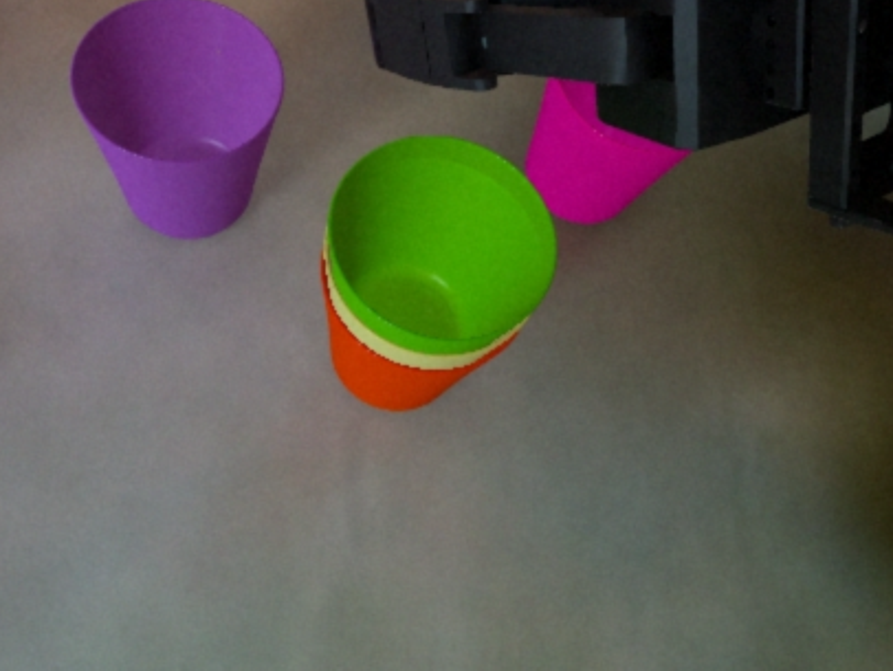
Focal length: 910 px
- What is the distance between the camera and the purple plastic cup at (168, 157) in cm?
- Its depth is about 42.4 cm.
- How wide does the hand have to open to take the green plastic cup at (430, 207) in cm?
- About 8.2 cm.
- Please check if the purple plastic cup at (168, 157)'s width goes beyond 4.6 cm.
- Yes
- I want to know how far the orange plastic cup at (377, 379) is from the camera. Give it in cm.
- Around 34.2 cm.
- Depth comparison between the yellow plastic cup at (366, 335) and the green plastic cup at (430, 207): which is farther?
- Farther: the green plastic cup
